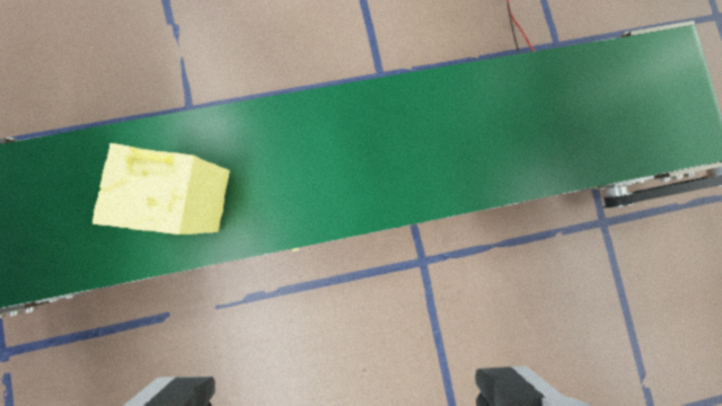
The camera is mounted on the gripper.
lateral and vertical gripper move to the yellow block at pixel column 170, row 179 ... left: 5.1 inches, then up: 3.2 inches
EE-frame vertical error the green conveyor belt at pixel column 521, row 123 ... up: 6.0 inches
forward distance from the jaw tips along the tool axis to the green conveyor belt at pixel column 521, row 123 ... 6.8 inches
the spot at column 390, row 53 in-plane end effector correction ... right: 2.2 inches, then up: 10.5 inches
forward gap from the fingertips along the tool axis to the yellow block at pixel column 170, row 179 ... 4.6 inches
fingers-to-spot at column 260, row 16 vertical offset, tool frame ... up: 12.3 inches
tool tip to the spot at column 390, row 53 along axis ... 9.7 inches
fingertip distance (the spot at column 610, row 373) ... 16.6 inches
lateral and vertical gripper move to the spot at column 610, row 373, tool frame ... right: 12.6 inches, then down: 5.2 inches
